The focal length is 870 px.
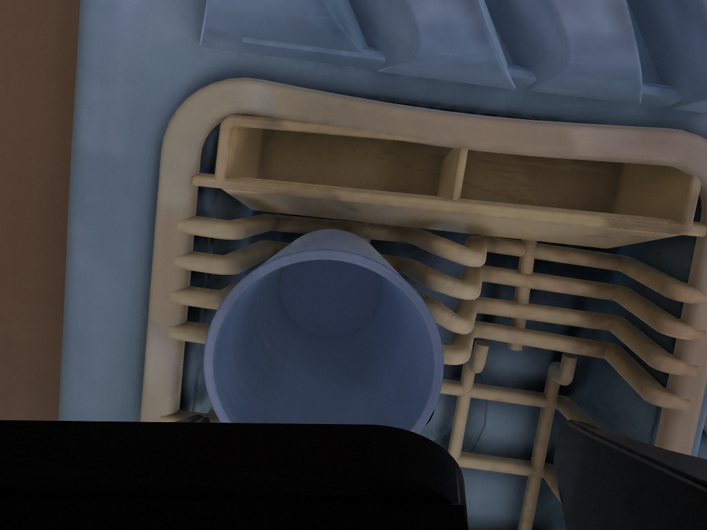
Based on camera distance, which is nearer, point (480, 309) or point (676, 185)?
point (676, 185)

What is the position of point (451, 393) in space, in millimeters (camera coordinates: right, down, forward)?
(30, 39, 265)

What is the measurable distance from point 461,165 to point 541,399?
0.10m

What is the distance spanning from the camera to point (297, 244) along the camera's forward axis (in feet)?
0.64

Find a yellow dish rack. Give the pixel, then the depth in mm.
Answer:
[369, 169], 239 mm

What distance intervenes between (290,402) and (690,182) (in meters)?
0.10

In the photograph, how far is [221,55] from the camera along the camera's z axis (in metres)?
0.20

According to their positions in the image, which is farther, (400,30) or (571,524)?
(400,30)

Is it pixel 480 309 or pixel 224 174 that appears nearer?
pixel 224 174

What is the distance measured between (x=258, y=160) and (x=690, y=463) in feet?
0.50

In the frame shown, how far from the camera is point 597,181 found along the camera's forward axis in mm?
238

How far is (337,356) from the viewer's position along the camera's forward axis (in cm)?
23.2

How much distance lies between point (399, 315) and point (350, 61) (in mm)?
62

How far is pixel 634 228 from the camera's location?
0.656 feet

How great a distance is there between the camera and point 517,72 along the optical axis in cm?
19.4

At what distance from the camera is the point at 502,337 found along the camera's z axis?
24.3 cm

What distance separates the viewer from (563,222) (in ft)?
0.66

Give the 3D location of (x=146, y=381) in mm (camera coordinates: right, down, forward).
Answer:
(-50, 28, 211)
